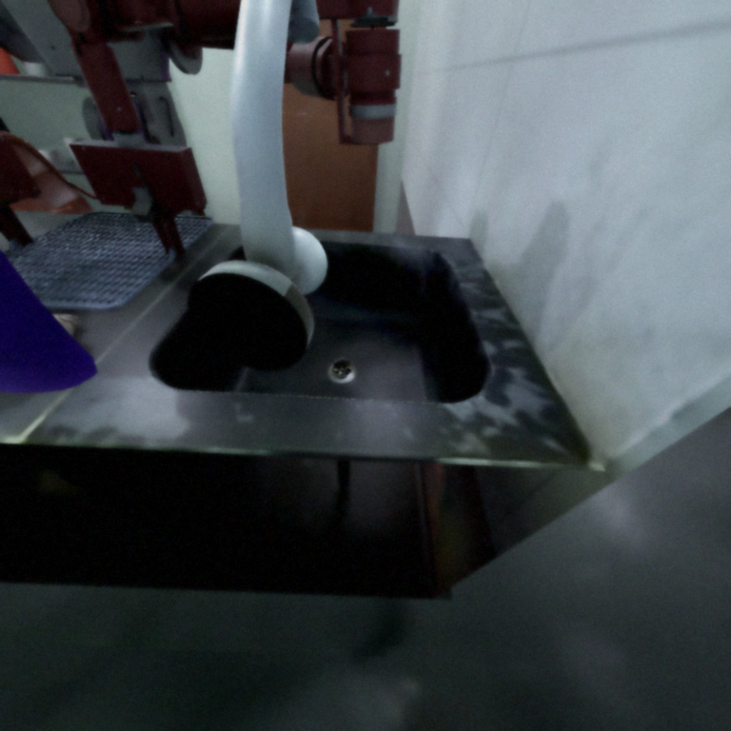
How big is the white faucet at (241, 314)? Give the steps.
Physical size ≈ 7.0 cm
Endpoints: (188, 310), (312, 320)
Size in the image = √((312 - 188)² + (320 - 310)²) = 124 px
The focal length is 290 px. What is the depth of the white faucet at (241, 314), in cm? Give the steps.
Distance = focal length · physical size / size in the image = 290 · 7.0 / 124 = 16.4 cm
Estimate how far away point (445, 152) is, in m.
0.984
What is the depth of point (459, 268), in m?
0.588
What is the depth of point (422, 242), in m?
0.677
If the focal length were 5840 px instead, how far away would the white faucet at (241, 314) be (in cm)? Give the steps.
Distance = focal length · physical size / size in the image = 5840 · 7.0 / 124 = 329.7 cm
